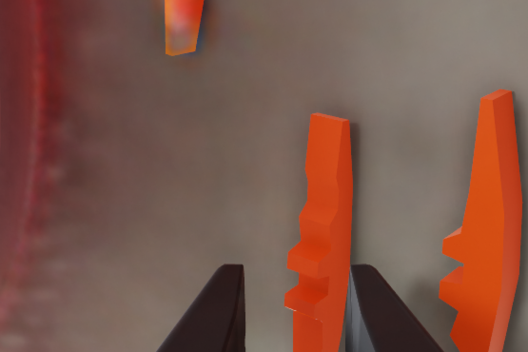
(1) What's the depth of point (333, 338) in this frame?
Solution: Roughly 13.3 cm.
